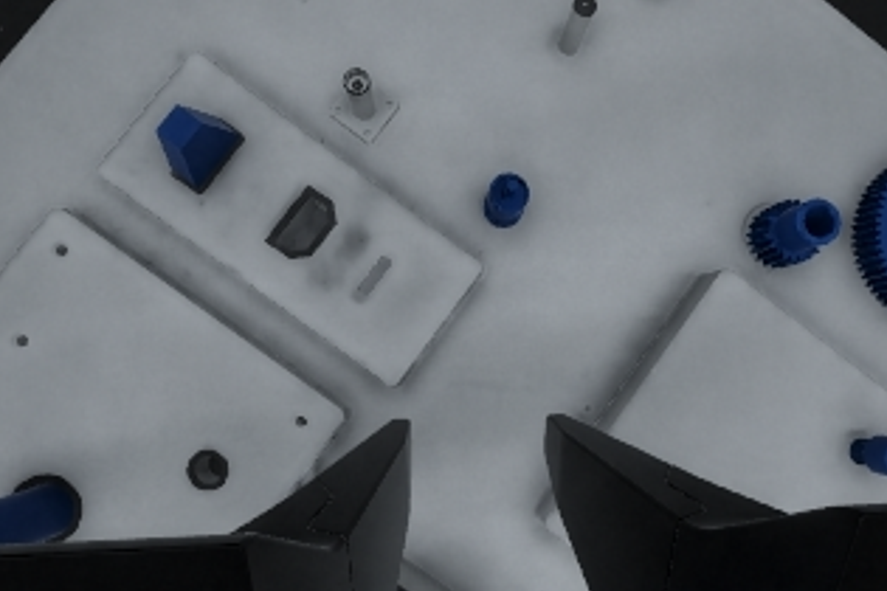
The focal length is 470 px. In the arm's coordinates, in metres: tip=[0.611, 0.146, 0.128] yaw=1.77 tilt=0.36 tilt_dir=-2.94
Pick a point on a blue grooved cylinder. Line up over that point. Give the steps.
Blue grooved cylinder: at (499, 212)
Where the gripper would land: (464, 415)
Offset right in the picture ≈ 0.012 m
Offset up in the picture ≈ 0.067 m
Picture right, in the arm's axes = (cos(yaw), sin(yaw)) = (cos(1.77), sin(1.77)) = (-0.198, 0.980)
Picture up, in the arm's axes = (-sin(yaw), cos(yaw)) = (-0.980, -0.198)
Move = offset right * picture right + offset up * picture up = 0.012 * (-0.198, 0.980) + 0.067 * (-0.980, -0.198) = (-0.068, -0.002) m
New position = tip + move = (0.611, 0.146) + (-0.068, -0.002) = (0.543, 0.144) m
Distance to move = sqrt((-0.068)^2 + (-0.002)^2) = 0.068 m
Already lined up (within 0.02 m)? 0.068 >= 0.02, so no
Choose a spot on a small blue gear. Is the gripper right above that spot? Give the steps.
Small blue gear: at (778, 226)
Where the gripper would land: (464, 415)
Offset right in the picture ≈ 0.108 m
Offset up in the picture ≈ 0.063 m
Picture right, in the arm's axes = (cos(yaw), sin(yaw)) = (cos(1.77), sin(1.77)) = (-0.198, 0.980)
Picture up, in the arm's axes = (-sin(yaw), cos(yaw)) = (-0.980, -0.198)
Move = offset right * picture right + offset up * picture up = 0.108 * (-0.198, 0.980) + 0.063 * (-0.980, -0.198) = (-0.083, 0.093) m
New position = tip + move = (0.611, 0.146) + (-0.083, 0.093) = (0.528, 0.239) m
Distance to move = sqrt((-0.083)^2 + 0.093^2) = 0.125 m
Lined up (within 0.02 m)? 0.125 >= 0.02, so no
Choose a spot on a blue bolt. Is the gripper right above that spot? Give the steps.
Blue bolt: at (874, 451)
Where the gripper would land: (464, 415)
Offset right in the picture ≈ 0.127 m
Offset up in the picture ≈ -0.012 m
Picture right, in the arm's axes = (cos(yaw), sin(yaw)) = (cos(1.77), sin(1.77)) = (-0.198, 0.980)
Picture up, in the arm's axes = (-sin(yaw), cos(yaw)) = (-0.980, -0.198)
Move = offset right * picture right + offset up * picture up = 0.127 * (-0.198, 0.980) + (-0.012) * (-0.980, -0.198) = (-0.013, 0.127) m
New position = tip + move = (0.611, 0.146) + (-0.013, 0.127) = (0.598, 0.273) m
Distance to move = sqrt((-0.013)^2 + 0.127^2) = 0.128 m
Lined up (within 0.02 m)? 0.128 >= 0.02, so no
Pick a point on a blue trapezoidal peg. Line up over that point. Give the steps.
Blue trapezoidal peg: at (201, 144)
Where the gripper would land: (464, 415)
Offset right in the picture ≈ -0.077 m
Offset up in the picture ≈ 0.084 m
Picture right, in the arm's axes = (cos(yaw), sin(yaw)) = (cos(1.77), sin(1.77)) = (-0.198, 0.980)
Picture up, in the arm's axes = (-sin(yaw), cos(yaw)) = (-0.980, -0.198)
Move = offset right * picture right + offset up * picture up = -0.077 * (-0.198, 0.980) + 0.084 * (-0.980, -0.198) = (-0.067, -0.092) m
New position = tip + move = (0.611, 0.146) + (-0.067, -0.092) = (0.544, 0.054) m
Distance to move = sqrt((-0.067)^2 + (-0.092)^2) = 0.114 m
Already lined up (within 0.02 m)? 0.114 >= 0.02, so no
